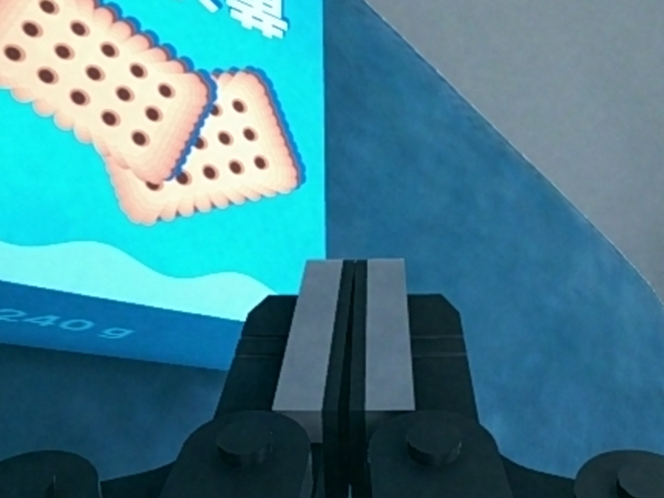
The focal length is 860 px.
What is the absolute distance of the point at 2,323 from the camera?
9.05 inches

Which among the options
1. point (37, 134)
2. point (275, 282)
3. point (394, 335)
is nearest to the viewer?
point (394, 335)

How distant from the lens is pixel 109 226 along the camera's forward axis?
22.3cm

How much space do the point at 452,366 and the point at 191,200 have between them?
0.152 meters

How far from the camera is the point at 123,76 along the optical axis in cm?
23.9

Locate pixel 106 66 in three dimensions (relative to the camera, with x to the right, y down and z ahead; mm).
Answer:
(-61, -49, 236)

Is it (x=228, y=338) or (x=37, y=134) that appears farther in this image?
(x=228, y=338)

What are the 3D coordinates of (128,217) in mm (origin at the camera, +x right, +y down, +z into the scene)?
(-52, -8, 227)

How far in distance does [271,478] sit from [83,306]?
0.505 feet

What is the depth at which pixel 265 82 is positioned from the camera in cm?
27.2

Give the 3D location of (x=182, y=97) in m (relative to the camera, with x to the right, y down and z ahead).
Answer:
(-0.043, -0.044, 0.249)

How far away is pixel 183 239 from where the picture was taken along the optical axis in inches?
9.27

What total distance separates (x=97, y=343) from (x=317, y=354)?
0.168 meters

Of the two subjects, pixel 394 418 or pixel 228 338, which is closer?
pixel 394 418

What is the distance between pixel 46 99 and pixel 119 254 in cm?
4.3

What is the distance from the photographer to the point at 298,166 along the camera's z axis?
0.886 feet

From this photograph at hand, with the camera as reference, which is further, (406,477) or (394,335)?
(394,335)

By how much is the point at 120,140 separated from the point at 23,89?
27 millimetres

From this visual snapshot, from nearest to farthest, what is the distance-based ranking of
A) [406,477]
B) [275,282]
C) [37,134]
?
1. [406,477]
2. [37,134]
3. [275,282]

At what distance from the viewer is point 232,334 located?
250 millimetres

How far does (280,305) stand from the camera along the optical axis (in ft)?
0.378

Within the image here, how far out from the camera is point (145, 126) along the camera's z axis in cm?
23.8

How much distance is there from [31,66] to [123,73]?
26 mm
